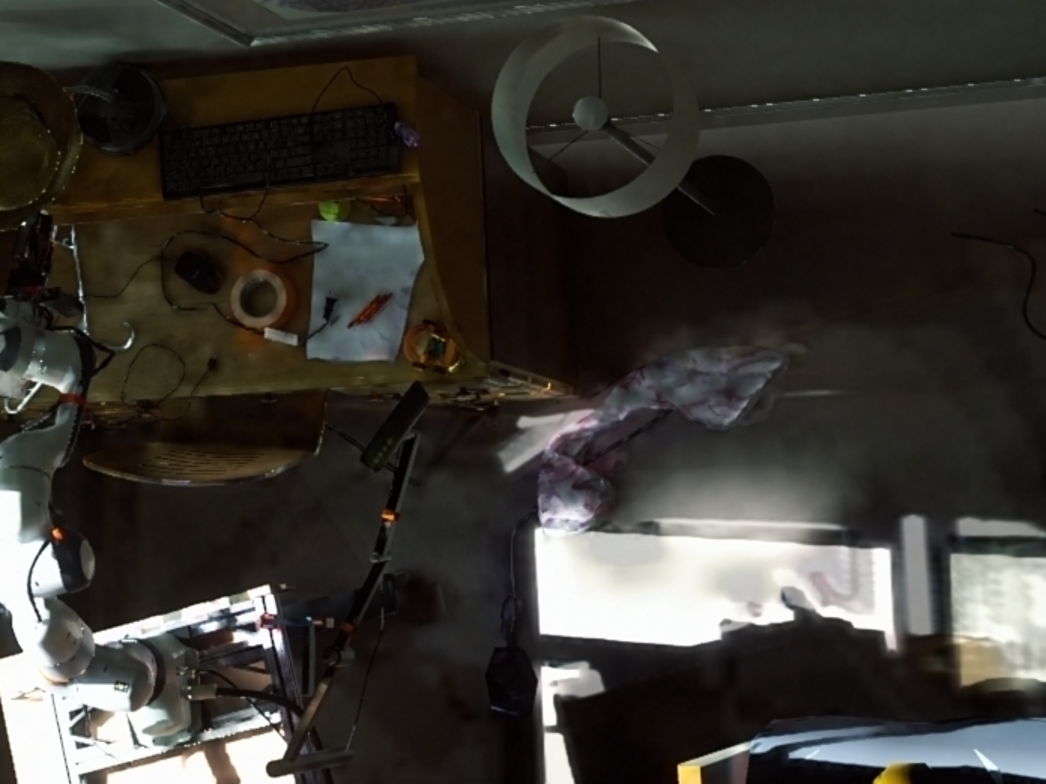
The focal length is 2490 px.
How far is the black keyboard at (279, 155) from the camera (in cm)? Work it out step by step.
Real span: about 12.9 cm
Edges: (275, 117), (284, 187)
Span in the image = sqrt((284 - 275)^2 + (187 - 117)^2) = 71 px
Distance from the camera = focal length * real span / span in the image = 2490 * 12.9 / 71 = 452.4 cm
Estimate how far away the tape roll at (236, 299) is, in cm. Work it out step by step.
Real span: about 12.9 cm
Edges: (231, 291), (294, 307)
Span in the image = sqrt((294 - 231)^2 + (307 - 291)^2) = 65 px
Distance from the camera = focal length * real span / span in the image = 2490 * 12.9 / 65 = 494.2 cm
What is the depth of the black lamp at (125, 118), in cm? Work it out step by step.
Real span: about 17.1 cm
Edges: (103, 64), (138, 150)
Span in the image = sqrt((138 - 103)^2 + (150 - 64)^2) = 93 px
Distance from the camera = focal length * real span / span in the image = 2490 * 17.1 / 93 = 457.8 cm
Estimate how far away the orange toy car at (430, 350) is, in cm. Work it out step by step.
Real span: about 11.4 cm
Edges: (414, 326), (447, 374)
Span in the image = sqrt((447 - 414)^2 + (374 - 326)^2) = 58 px
Distance from the camera = focal length * real span / span in the image = 2490 * 11.4 / 58 = 489.4 cm
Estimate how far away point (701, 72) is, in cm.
493.7
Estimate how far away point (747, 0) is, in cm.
436.0
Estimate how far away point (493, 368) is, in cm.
490.6
